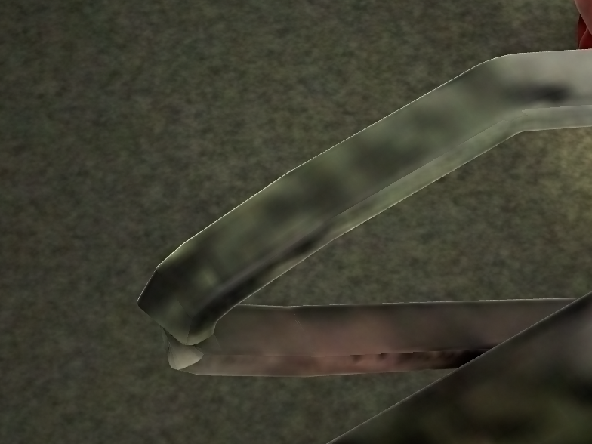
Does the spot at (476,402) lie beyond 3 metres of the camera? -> No.
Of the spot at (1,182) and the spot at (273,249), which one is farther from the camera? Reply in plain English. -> The more distant is the spot at (1,182).
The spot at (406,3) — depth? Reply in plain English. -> The camera is 1.92 metres from the spot at (406,3).
